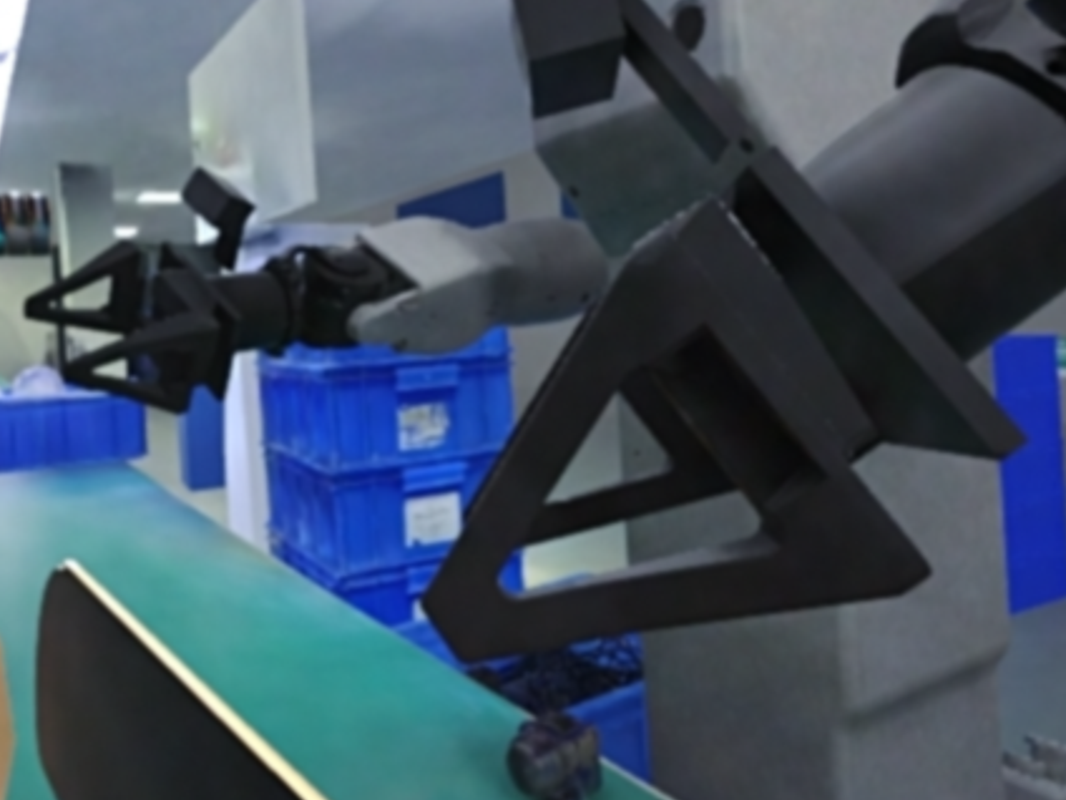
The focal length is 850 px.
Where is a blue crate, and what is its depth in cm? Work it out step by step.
Position in the image: (348, 406)
Endpoints: (384, 360), (390, 462)
Size in pixels = √((390 − 384)² + (462 − 360)²) = 102 px
True size ≈ 17.0 cm
Depth = focal length × true size / size in pixels = 850 × 17.0 / 102 = 141.7 cm
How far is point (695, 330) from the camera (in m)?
0.135
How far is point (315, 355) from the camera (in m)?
1.438
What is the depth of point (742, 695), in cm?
52.4
